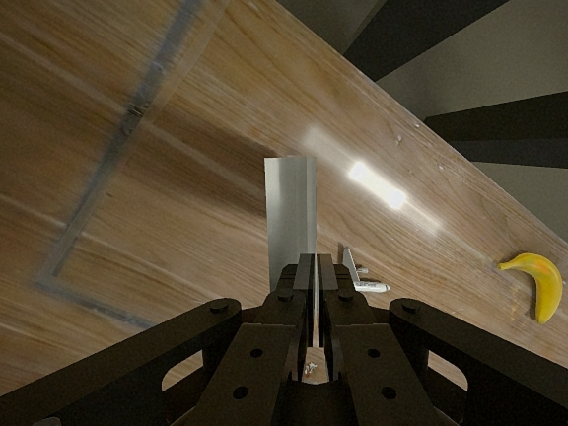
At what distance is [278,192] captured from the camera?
0.380 feet

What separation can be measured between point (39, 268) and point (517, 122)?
1.081 metres

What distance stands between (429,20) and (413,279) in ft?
1.651

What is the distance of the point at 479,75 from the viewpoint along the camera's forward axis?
1189 mm

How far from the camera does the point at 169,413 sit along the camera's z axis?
70 mm

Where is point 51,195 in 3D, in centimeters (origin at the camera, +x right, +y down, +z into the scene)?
(-29.3, -2.2, 39.0)

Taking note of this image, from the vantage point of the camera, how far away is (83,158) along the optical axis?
0.380m

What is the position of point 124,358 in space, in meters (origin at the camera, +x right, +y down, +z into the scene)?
(-0.033, 0.031, 0.063)

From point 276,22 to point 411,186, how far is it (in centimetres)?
29.6

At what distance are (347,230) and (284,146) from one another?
0.525 ft

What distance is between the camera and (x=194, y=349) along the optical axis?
0.069 meters

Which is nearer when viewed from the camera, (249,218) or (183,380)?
(183,380)

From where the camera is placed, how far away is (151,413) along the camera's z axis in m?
0.063

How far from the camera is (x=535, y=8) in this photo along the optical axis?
1.128 metres

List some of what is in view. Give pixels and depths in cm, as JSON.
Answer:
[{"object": "yellow banana", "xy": [543, 279], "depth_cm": 42.8}]

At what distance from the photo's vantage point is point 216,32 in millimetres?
351

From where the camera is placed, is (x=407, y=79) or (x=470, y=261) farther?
(x=407, y=79)

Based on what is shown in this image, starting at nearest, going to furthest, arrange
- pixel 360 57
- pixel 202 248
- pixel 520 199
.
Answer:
1. pixel 202 248
2. pixel 360 57
3. pixel 520 199
